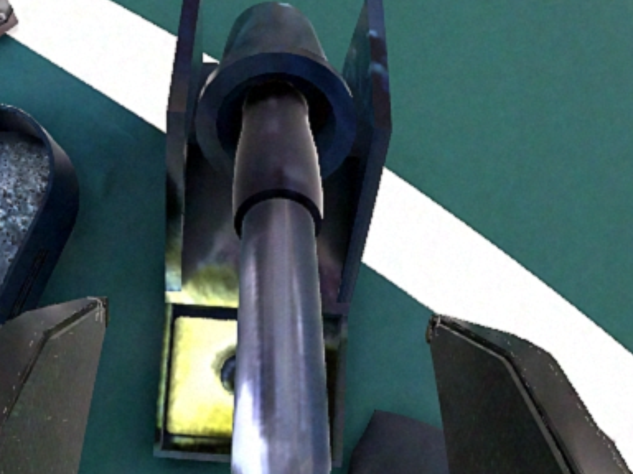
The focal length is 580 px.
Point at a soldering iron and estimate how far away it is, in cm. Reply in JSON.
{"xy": [271, 144], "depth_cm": 13.5}
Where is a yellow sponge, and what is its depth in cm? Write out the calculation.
Location: (200, 343)
Edges: (198, 435), (205, 319)
Span in pixels = √((205 - 198)² + (435 - 319)²) = 116 px
True span ≈ 4.8 cm
Depth = focal length × true span / span in pixels = 580 × 4.8 / 116 = 24.0 cm
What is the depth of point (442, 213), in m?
0.27
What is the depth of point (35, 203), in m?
0.26
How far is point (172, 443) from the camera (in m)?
0.23
